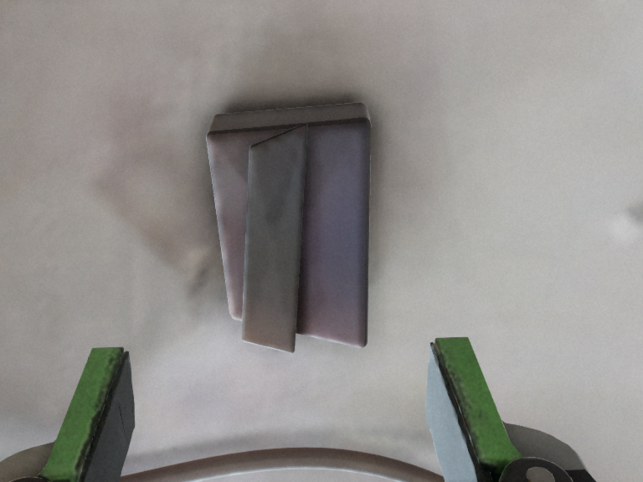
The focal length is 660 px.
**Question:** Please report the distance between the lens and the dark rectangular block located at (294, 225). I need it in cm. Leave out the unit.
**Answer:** 19.8

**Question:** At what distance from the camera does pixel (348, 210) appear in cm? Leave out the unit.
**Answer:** 19.9

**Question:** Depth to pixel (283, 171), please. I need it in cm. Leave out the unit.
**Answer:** 19.3

